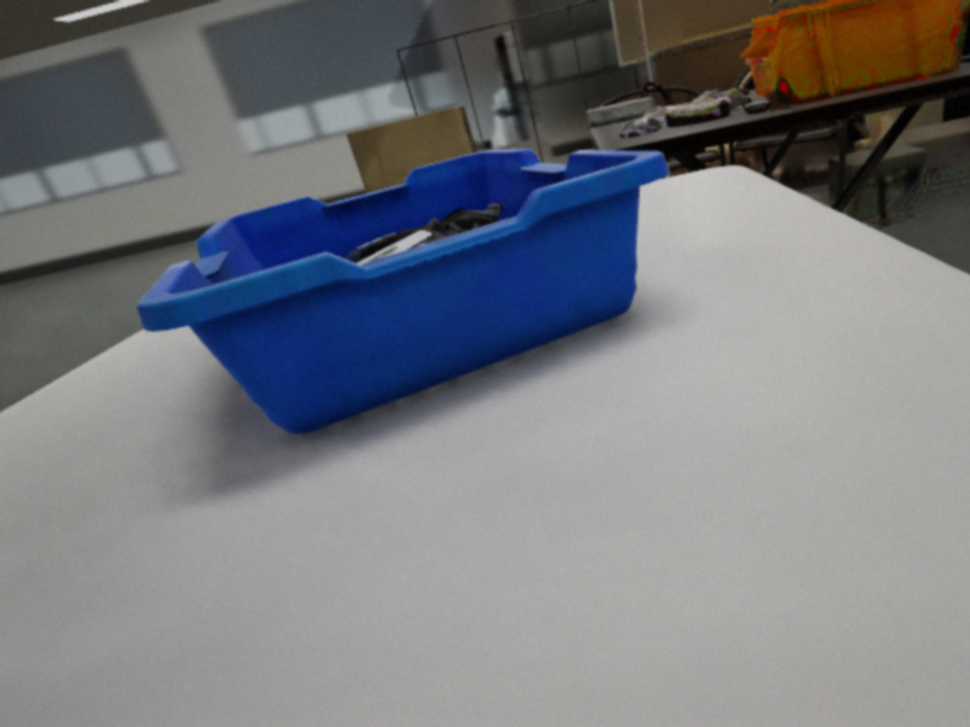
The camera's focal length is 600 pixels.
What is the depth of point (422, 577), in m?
0.176
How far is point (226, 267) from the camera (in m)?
0.379
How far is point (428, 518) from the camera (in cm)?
20.1
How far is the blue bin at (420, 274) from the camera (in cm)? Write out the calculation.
Real size ≈ 20.0 cm
Endpoints: (204, 346), (639, 202)
Apparent size = √((639 − 204)² + (346 − 202)²) = 458 px
Distance = focal length × real size / apparent size = 600 × 20.0 / 458 = 26.2 cm
